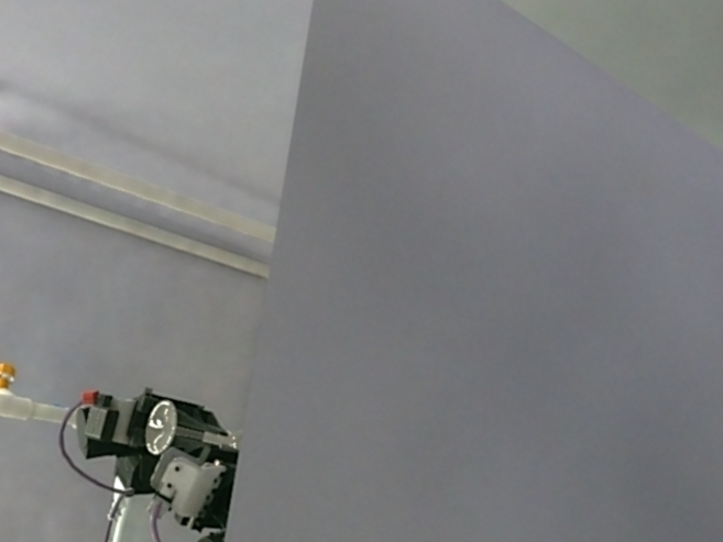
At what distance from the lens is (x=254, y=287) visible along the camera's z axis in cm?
205.7

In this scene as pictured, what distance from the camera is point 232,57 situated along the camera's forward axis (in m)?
1.003

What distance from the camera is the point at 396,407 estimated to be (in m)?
0.653

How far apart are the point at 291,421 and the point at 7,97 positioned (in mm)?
964

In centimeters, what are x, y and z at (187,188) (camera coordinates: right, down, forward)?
(-30.0, -14.2, 165.2)

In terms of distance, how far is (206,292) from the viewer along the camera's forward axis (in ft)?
6.509

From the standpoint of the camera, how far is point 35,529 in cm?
174.6

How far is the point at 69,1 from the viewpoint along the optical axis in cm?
95.2

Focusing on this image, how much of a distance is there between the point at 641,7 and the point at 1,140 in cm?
185.5

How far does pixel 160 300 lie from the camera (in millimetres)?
1919

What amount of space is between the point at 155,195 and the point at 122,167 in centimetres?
18.8

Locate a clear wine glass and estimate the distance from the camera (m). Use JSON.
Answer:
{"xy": [159, 443], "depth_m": 1.167}

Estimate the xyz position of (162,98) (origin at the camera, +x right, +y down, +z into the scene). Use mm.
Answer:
(-249, -216, 1195)

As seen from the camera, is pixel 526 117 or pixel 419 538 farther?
pixel 526 117

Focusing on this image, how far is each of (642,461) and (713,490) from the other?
0.127 meters

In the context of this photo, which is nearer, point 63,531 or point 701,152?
point 701,152

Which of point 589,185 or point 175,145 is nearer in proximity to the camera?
point 589,185

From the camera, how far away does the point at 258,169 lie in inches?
56.26
